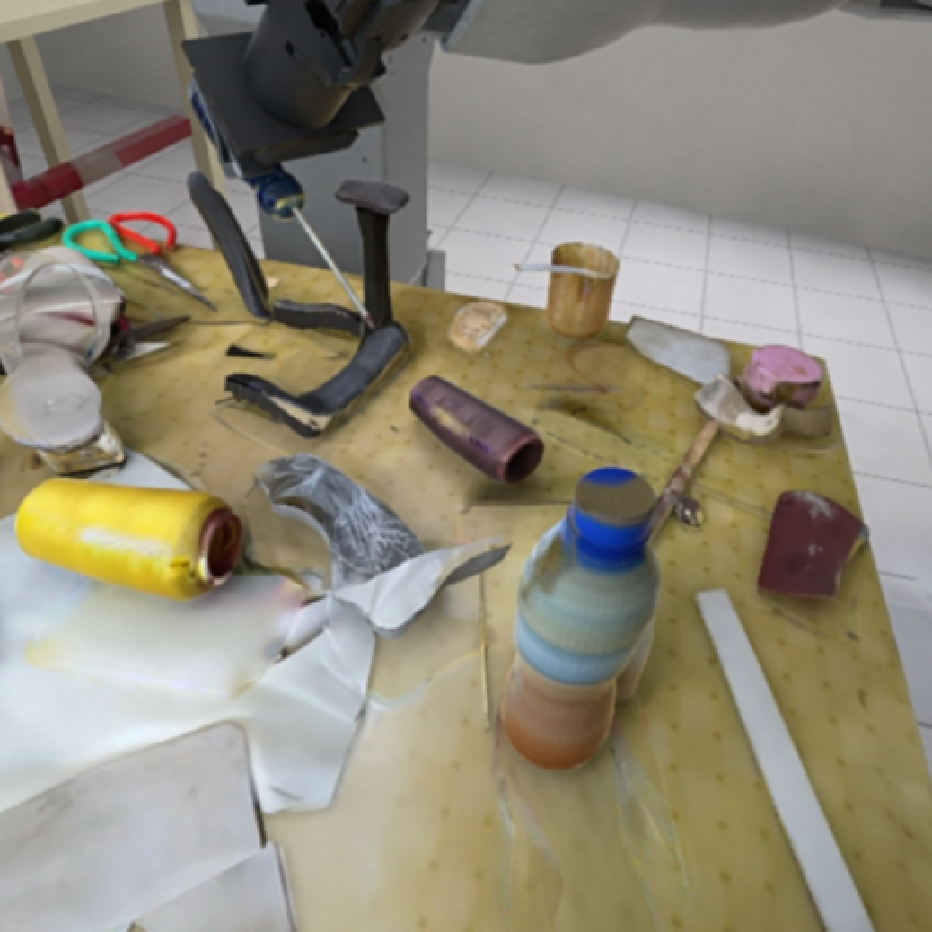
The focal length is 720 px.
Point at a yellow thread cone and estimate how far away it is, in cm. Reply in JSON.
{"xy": [155, 550], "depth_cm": 41.7}
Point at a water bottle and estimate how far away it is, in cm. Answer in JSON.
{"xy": [545, 719], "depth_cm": 37.0}
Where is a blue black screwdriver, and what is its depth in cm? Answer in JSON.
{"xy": [272, 187], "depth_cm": 48.4}
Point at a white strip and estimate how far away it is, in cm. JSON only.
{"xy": [817, 868], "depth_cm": 37.0}
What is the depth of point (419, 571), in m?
0.429
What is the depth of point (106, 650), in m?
0.428
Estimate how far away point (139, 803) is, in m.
0.365
